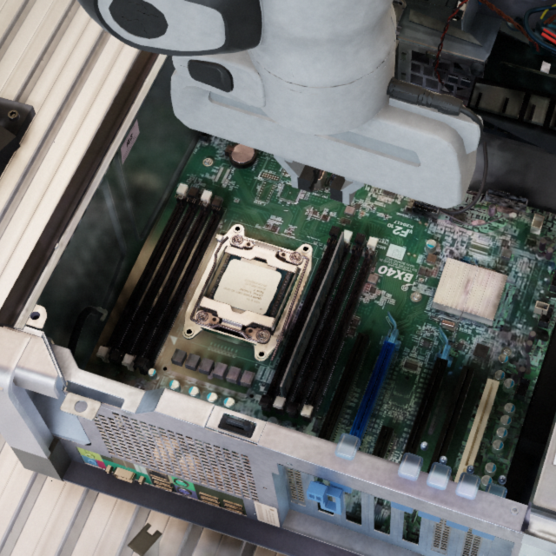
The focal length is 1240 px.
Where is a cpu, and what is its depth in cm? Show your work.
Pixel: (244, 291)
Edges: (223, 275), (276, 297)
Apparent span = √((276 − 223)² + (297 − 275)²) = 57 px
Real span ≈ 4.4 cm
Distance = focal length × real span ÷ apparent span = 1240 × 4.4 ÷ 57 = 95.7 cm
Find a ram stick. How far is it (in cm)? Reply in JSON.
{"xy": [319, 297], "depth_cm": 90.3}
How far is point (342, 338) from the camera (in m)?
0.91
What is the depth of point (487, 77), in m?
0.94
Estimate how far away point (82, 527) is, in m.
0.87
